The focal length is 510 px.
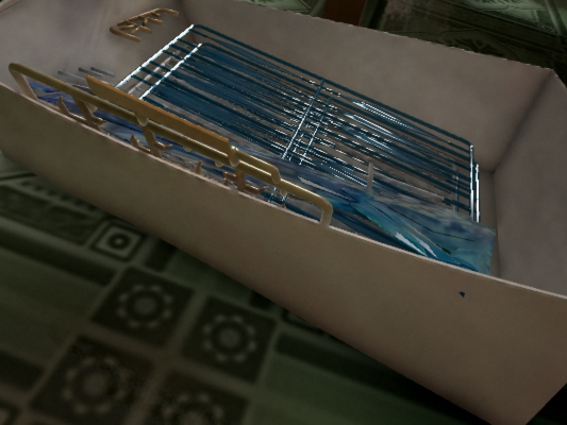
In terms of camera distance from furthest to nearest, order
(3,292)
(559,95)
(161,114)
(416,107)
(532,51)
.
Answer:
(532,51) > (416,107) > (559,95) > (3,292) > (161,114)

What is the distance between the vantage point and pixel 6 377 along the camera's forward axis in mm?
214

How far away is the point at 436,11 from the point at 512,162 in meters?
0.40

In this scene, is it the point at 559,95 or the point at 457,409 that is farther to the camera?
the point at 559,95

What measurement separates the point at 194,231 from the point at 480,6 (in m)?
0.68

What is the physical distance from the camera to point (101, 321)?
0.796 feet

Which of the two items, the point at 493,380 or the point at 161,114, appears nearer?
the point at 161,114

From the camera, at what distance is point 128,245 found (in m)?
0.28

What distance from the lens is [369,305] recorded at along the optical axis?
22.6 centimetres

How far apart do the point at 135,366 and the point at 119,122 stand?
12.9 cm

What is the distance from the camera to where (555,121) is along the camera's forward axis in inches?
13.05

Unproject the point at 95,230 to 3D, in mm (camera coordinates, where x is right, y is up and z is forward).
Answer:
(-104, -10, 284)

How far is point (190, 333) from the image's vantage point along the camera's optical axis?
24.8 cm

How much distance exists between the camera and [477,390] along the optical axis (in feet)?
0.78

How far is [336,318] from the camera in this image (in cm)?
24.8

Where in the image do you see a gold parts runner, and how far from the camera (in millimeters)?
(271,177), 189 millimeters

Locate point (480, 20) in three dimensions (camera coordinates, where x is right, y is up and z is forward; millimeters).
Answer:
(269, 263, 704)

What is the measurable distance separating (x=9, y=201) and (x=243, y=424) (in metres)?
0.18
